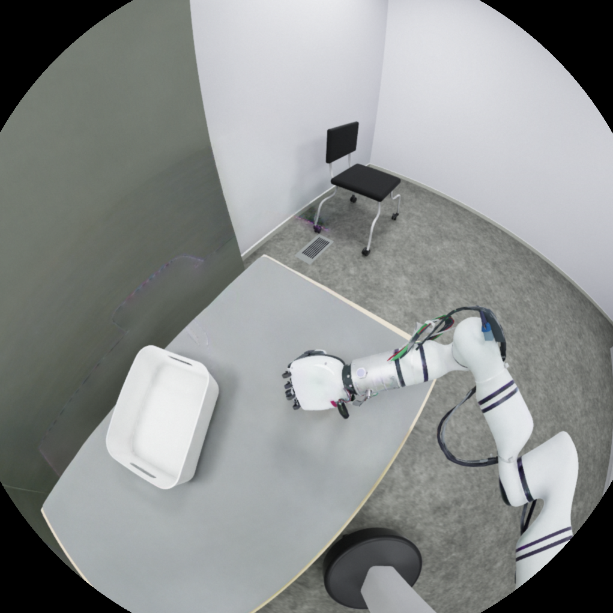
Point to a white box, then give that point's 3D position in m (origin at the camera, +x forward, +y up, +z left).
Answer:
(148,439), at (0.423, -0.311, 0.368)

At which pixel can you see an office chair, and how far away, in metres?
(381, 185), 1.573 metres

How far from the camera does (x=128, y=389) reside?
0.423 m

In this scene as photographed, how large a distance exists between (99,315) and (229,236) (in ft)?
2.823

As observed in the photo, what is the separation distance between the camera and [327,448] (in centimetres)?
43.9

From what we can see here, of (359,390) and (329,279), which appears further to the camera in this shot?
(329,279)

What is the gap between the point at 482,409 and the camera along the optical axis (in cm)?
23.7

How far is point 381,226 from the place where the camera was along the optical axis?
204.0 centimetres

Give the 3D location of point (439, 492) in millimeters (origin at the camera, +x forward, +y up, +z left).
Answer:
(897, -997, -714)

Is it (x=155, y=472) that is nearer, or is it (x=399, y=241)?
(x=155, y=472)

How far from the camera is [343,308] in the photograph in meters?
0.631

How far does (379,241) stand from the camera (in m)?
1.922

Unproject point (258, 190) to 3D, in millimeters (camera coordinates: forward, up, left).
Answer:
(1520, 798, 330)

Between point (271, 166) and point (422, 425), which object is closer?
point (422, 425)

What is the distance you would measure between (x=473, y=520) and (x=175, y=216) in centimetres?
228.6

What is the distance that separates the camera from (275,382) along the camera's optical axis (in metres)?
0.521

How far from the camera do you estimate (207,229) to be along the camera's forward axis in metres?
1.201

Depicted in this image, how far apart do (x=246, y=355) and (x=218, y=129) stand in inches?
46.39

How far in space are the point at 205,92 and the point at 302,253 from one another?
1.305 metres
